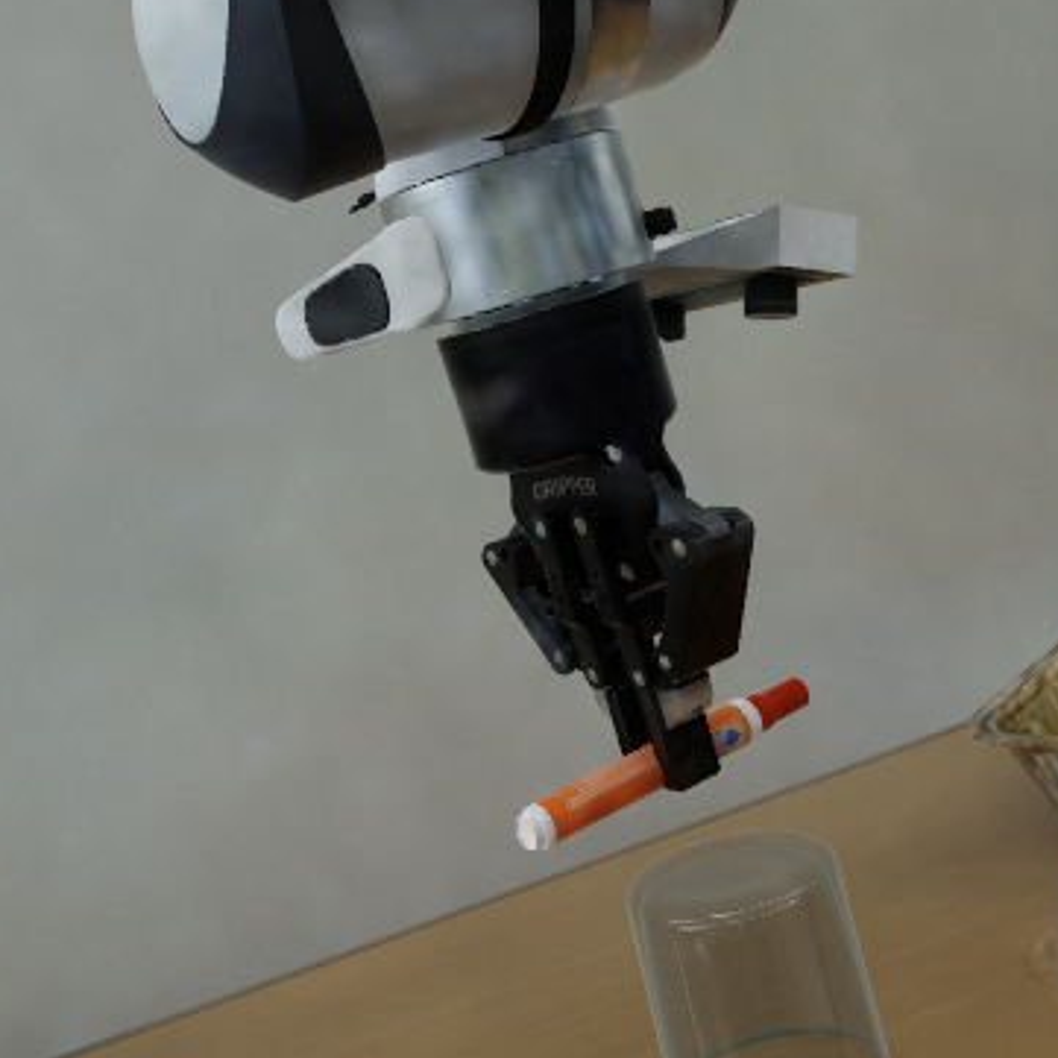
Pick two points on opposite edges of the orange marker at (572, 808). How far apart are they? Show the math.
Real span ≈ 5.8 cm
Endpoints: (518, 837), (659, 763)
Apparent span = sqrt((659 - 518)^2 + (837 - 763)^2) = 159 px
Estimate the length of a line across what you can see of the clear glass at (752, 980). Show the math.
Real span ≈ 7.7 cm
Endpoints: (651, 1004), (860, 956)
Apparent span = sqrt((860 - 651)^2 + (1004 - 956)^2) = 214 px
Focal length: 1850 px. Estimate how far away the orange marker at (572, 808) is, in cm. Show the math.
Depth = focal length * real span / apparent span = 1850 * 5.8 / 159 = 67.5 cm
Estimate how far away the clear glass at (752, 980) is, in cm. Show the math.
Depth = focal length * real span / apparent span = 1850 * 7.7 / 214 = 66.6 cm
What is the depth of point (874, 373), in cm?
103.0
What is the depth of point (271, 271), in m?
0.926
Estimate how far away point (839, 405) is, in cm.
102.5
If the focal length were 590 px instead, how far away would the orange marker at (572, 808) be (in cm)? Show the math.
Depth = focal length * real span / apparent span = 590 * 5.8 / 159 = 21.5 cm
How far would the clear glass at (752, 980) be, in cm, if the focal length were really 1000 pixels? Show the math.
Depth = focal length * real span / apparent span = 1000 * 7.7 / 214 = 36.0 cm
